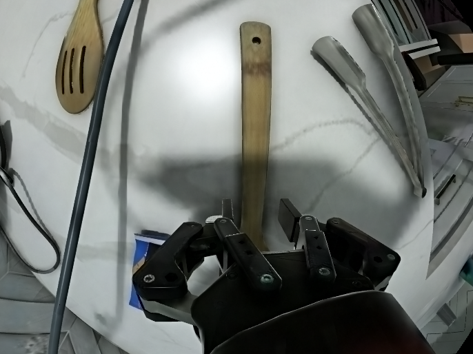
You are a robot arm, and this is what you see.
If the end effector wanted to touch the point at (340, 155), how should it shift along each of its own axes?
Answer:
8.4cm right, 4.6cm up, 1.0cm forward
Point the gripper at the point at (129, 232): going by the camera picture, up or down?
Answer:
down
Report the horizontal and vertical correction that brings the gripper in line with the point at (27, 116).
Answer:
25.3cm left, 10.0cm up
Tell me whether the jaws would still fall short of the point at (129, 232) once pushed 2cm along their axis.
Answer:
no
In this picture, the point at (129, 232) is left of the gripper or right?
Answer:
left
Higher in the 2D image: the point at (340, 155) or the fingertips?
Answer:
the point at (340, 155)
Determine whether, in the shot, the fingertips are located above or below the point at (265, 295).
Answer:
above
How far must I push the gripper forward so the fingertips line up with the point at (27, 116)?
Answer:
0.9cm
